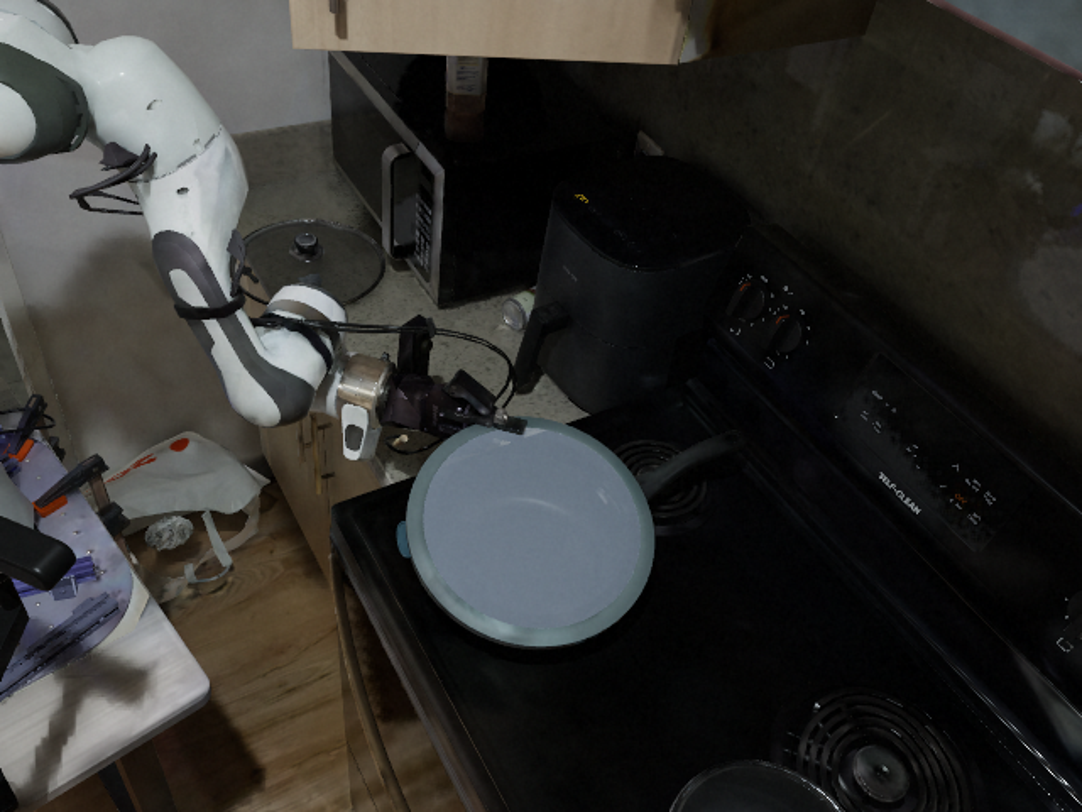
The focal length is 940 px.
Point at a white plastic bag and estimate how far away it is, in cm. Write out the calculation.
Location: (190, 481)
Edge pixels: (147, 529), (264, 477)
Apparent size = √((264 − 147)² + (529 − 477)²) = 128 px
Real size ≈ 26.5 cm
Depth = focal length × real size / apparent size = 940 × 26.5 / 128 = 194.6 cm
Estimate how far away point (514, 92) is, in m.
1.581
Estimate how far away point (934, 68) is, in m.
1.058
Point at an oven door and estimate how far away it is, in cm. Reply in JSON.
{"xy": [379, 751], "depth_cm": 105.0}
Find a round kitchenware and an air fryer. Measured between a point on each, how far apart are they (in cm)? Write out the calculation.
Round kitchenware: at (518, 511), depth ≈ 108.4 cm
Air fryer: at (614, 379), depth ≈ 136.9 cm
Difference in the image plane ≈ 20.9 cm
Depth difference = 136.9 − 108.4 = 28.5 cm
Total distance = √(difference in the image plane² + depth difference²) = √(20.9² + 28.5²) = 35.3 cm
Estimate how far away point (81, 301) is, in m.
1.794
